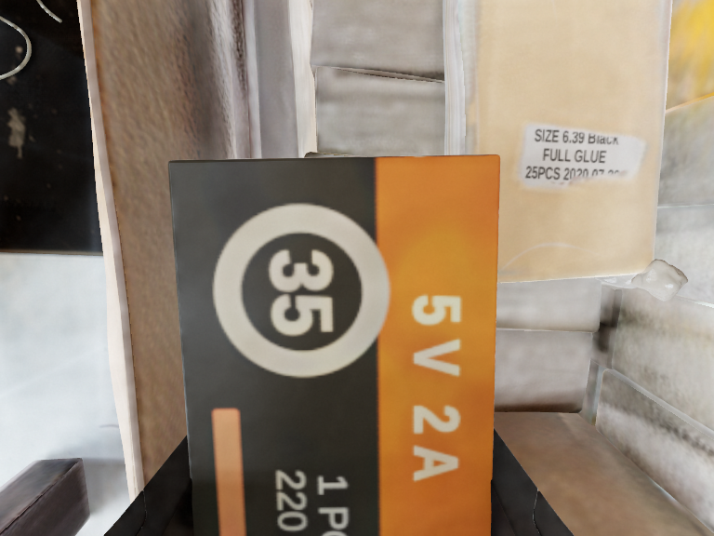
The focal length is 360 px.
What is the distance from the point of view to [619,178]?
0.163 meters

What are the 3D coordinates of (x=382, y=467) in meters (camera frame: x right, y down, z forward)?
(0.006, 0.050, 0.090)

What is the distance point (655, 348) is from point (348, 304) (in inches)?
6.99

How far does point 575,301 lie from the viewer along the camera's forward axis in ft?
0.678

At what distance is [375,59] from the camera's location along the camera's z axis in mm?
192

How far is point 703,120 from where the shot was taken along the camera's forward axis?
157 millimetres

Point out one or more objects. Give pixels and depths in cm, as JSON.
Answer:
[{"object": "packet", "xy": [680, 451], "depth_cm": 16.0}, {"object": "small product box", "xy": [373, 434], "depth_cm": 8.9}]

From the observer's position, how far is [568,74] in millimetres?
158

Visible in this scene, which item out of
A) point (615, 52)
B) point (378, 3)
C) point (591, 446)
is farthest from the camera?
point (591, 446)

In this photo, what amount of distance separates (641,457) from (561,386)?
47 millimetres

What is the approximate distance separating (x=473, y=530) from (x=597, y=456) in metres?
0.163

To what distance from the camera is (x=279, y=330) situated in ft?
0.284

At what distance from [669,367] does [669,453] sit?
0.039 metres

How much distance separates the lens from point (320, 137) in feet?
0.676

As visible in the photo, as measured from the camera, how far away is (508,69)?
15.7 cm

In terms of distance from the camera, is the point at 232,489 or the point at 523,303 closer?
the point at 232,489

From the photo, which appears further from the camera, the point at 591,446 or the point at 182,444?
the point at 591,446

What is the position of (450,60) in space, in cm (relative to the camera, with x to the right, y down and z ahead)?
(4.5, -9.9, 17.3)
